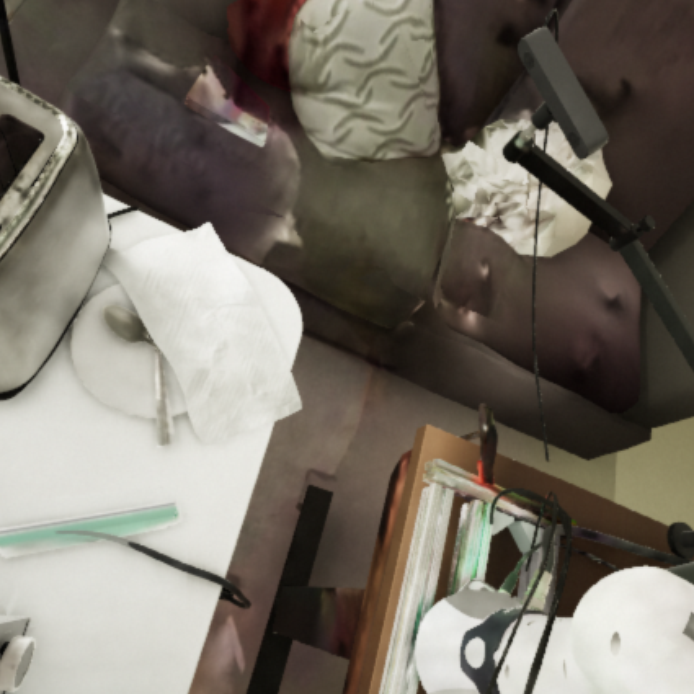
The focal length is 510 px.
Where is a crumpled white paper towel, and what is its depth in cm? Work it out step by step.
Pixel: (250, 373)
Endpoints: (157, 238), (259, 426)
Size in pixels = sqrt((259 - 157)^2 + (426 - 238)^2) = 214 px
Physical size ≈ 27.0 cm
Distance = focal length * physical size / size in pixels = 510 * 27.0 / 214 = 64.3 cm
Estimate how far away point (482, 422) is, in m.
0.785
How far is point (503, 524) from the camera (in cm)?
77.2
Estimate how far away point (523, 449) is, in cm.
180.9
